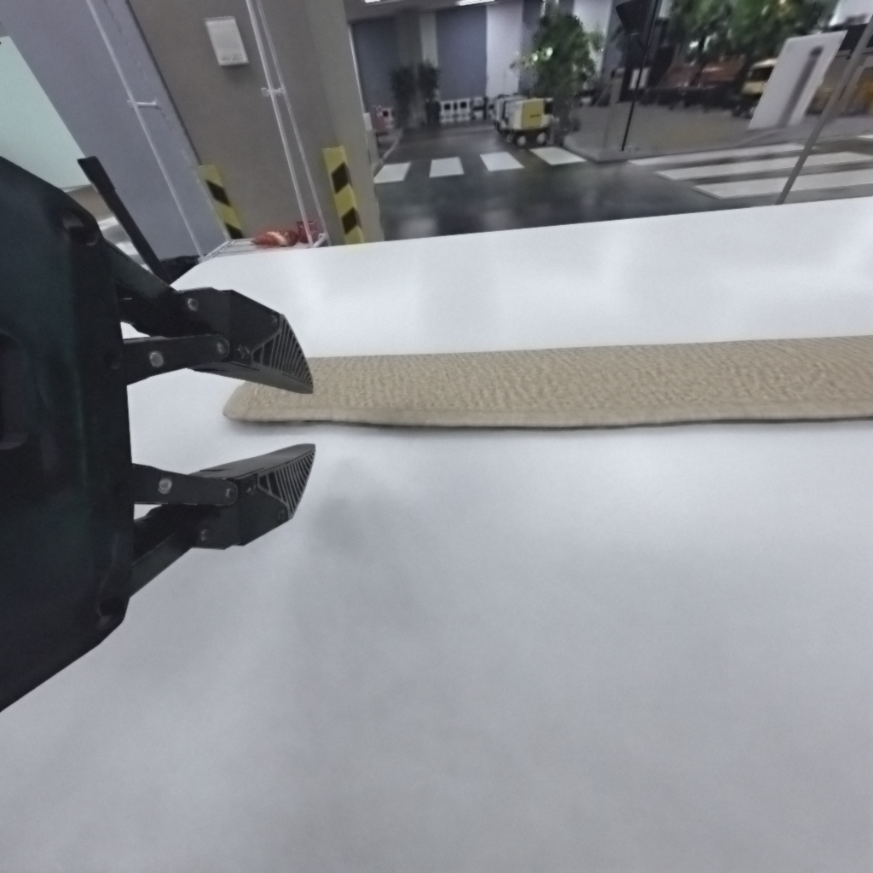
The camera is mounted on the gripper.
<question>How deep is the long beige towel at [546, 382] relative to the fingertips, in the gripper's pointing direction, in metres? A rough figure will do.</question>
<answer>0.05 m</answer>
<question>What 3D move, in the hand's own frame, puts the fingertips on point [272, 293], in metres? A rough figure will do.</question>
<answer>0.14 m left, 0.15 m up, 0.22 m forward</answer>
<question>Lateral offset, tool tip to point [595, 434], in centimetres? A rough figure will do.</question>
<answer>17 cm right</answer>
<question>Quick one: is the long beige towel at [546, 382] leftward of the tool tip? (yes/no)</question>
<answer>No</answer>
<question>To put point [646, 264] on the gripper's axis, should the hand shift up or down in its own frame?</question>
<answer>Up</answer>
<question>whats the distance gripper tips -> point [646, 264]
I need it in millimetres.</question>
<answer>400 mm</answer>
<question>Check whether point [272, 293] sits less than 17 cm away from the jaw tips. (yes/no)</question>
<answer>No</answer>
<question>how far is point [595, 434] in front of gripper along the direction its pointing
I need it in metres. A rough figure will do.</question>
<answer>0.03 m</answer>
